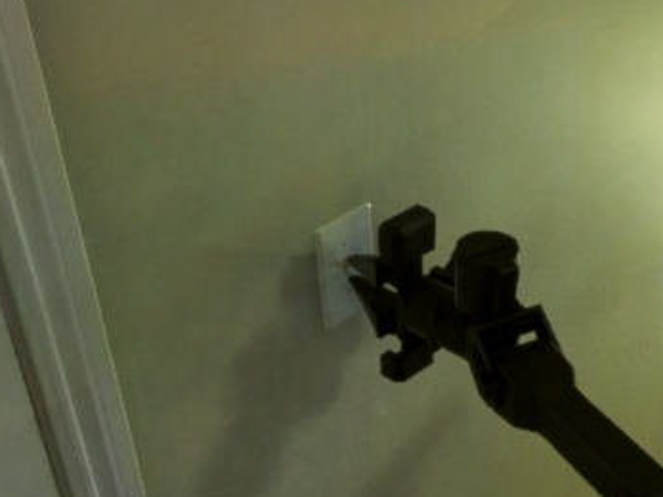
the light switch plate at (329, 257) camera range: 39.2 inches
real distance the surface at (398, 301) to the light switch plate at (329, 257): 4.0 inches
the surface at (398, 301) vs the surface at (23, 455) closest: the surface at (23, 455)
